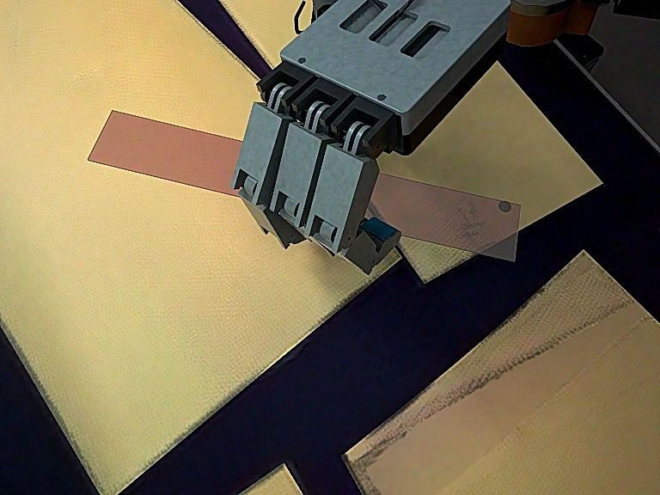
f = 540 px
From the lens, the surface at (360,3) is about 14.0 in away.
The camera's distance to the surface at (548,219) comes out to 19.1 in.
The photo places the surface at (271,215) at a depth of 14.8 in.
Taking the surface at (286,69) as the reference, the surface at (48,146) is farther away by 6.3 in.
The camera sees the surface at (268,388) at a depth of 16.4 in.
